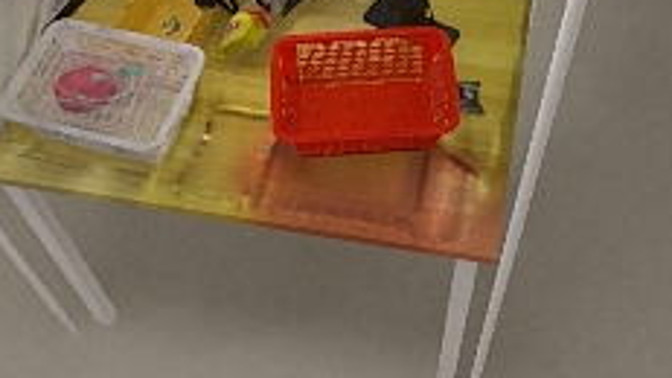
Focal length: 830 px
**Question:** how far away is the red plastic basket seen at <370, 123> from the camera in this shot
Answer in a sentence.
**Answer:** From the viewpoint of this photo, the red plastic basket seen at <370, 123> is 1.58 m away.

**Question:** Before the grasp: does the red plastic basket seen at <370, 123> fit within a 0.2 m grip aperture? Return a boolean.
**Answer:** false

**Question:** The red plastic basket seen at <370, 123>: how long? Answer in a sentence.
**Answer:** The real-world length of the red plastic basket seen at <370, 123> comes to approximately 0.34 m.

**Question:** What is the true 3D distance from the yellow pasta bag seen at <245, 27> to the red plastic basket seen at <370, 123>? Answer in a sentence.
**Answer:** A straight line from the yellow pasta bag seen at <245, 27> to the red plastic basket seen at <370, 123> would be 0.31 m long.

